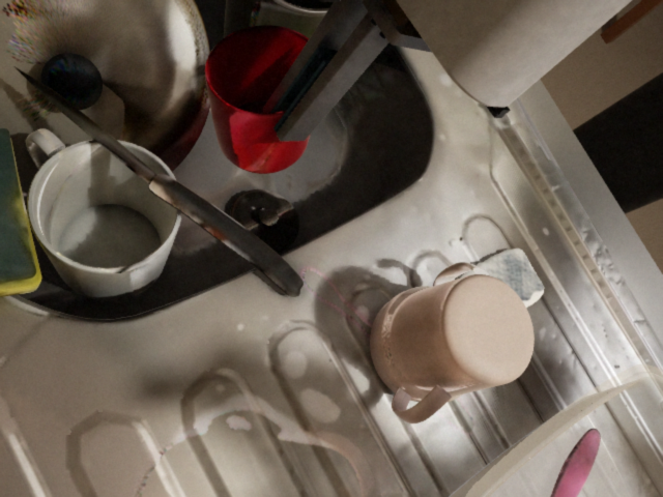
Input: Give the range difference of the spot at <602, 109> relative to the black handled utensil at <224, 224>.
Output: Estimated 1.575 m.
Input: depth of the pink utensil at <579, 458>
Output: Around 0.407 m.
Input: Tell me the distance between the camera and the beige-pink cup at <476, 344>.
Output: I'd say 0.308 m.
Input: does the camera sit more than 0.1 m from the spot at <255, 54>
Output: Yes.
Input: For this image, determine the depth of the spot at <285, 204>.
Output: Looks like 0.495 m.
Input: Estimate how far from the lens the spot at <74, 178> is.
Output: About 0.379 m.
Input: Distance from camera to the spot at <86, 229>: does it exceed 0.79 m?
Output: No.
Input: Are the camera and the spot at <258, 18> separated by more than 0.6 m?
Output: No.
